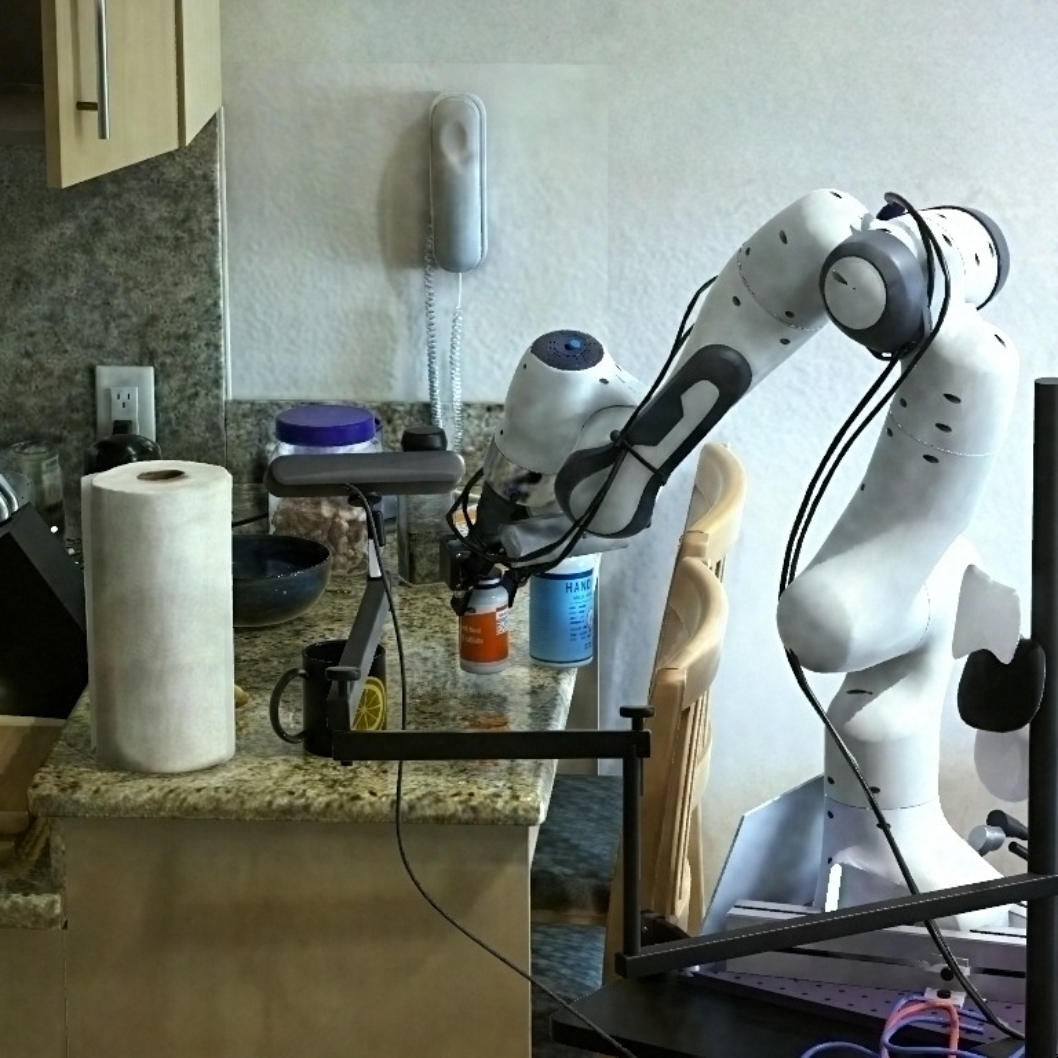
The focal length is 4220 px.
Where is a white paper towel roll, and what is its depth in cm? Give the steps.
Pixel: (177, 514)
Edge pixels: (155, 460), (160, 774)
Size in the image = √((160 - 155)² + (774 - 460)²) = 314 px
True size ≈ 30.6 cm
Depth = focal length × true size / size in the image = 4220 × 30.6 / 314 = 411.2 cm
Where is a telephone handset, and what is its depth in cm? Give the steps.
Pixel: (463, 167)
Edge pixels: (455, 95), (455, 272)
Size in the image = 272 - 95 = 177 px
True size ≈ 21.4 cm
Depth = focal length × true size / size in the image = 4220 × 21.4 / 177 = 510.2 cm
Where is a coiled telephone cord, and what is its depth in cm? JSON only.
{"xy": [430, 328], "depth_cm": 511.4}
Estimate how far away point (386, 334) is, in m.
5.158
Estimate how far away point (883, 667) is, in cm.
406.5
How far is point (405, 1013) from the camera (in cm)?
412.7
